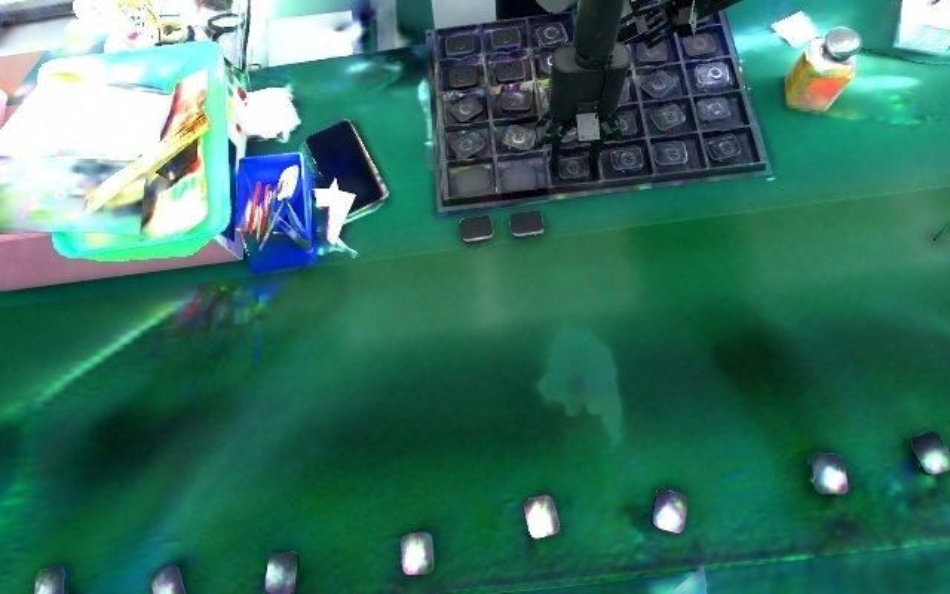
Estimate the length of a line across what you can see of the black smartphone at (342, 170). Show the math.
Real span ~ 8.0 cm
Opposite edges: (324, 181), (369, 155)
Span in pixels = sqrt((369 - 324)**2 + (181 - 155)**2) = 52 px
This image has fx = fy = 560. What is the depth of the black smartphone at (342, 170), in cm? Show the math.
Distance from the camera = focal length * real span / span in pixels = 560 * 8.0 / 52 = 86.2 cm
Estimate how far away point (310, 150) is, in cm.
88.4
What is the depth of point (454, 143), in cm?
86.3
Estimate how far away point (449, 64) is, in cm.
91.9
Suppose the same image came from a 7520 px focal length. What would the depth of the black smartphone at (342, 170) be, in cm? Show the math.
Distance from the camera = focal length * real span / span in pixels = 7520 * 8.0 / 52 = 1156.9 cm
